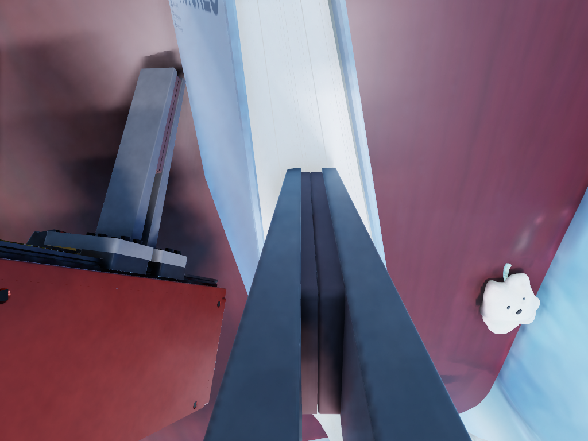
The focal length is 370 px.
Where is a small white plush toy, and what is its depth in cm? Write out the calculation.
Position in the image: (497, 314)
Edges: (480, 312), (530, 287)
Span in the image = sqrt((530 - 480)**2 + (312 - 287)**2) = 56 px
Real span ~ 5.1 cm
Distance from the camera = focal length * real span / span in the image = 370 * 5.1 / 56 = 33.7 cm
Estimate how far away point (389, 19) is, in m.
0.218
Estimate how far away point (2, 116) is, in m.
0.217
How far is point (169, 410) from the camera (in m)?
0.195
